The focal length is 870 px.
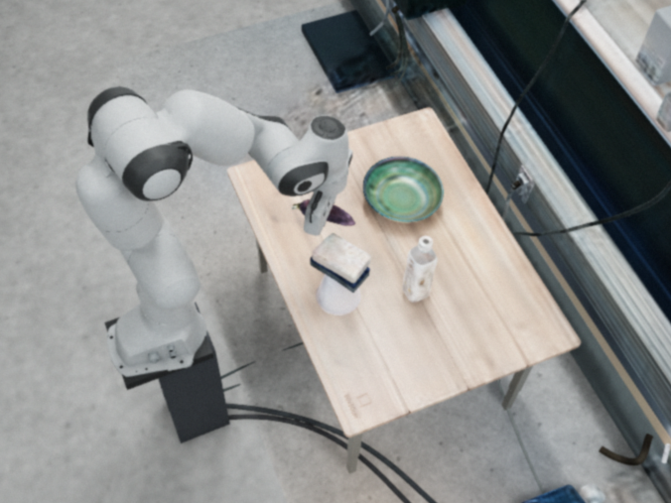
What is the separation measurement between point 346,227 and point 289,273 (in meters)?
0.197

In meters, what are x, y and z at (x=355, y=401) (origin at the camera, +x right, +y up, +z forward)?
(0.045, -0.333, 1.937)

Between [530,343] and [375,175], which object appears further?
[375,175]

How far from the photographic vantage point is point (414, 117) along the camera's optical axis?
94.42 inches

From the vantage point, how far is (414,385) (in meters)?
1.961

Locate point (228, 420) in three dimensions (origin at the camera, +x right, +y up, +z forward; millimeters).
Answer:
(-287, -454, 2346)

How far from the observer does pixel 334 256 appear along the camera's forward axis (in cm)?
194.5

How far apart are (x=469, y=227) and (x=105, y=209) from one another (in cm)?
103.2

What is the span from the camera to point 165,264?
164.4 centimetres

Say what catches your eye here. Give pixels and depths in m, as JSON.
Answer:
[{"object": "dark rectangular block", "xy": [329, 273], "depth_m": 1.964}, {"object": "green bowl", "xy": [415, 200], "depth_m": 2.232}, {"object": "black square slab", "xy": [335, 52], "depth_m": 3.105}, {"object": "translucent white cup", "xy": [345, 302], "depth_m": 2.028}, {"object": "translucent bottle", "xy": [426, 265], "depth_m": 1.945}]

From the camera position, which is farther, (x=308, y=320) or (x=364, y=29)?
(x=364, y=29)

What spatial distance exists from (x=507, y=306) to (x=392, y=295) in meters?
0.276

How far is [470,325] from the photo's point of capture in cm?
204.8

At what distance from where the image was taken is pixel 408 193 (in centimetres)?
224.3

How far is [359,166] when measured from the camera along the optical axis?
7.546 ft

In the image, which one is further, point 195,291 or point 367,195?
point 367,195

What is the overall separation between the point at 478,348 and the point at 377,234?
1.273 feet

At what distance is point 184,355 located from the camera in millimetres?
1956
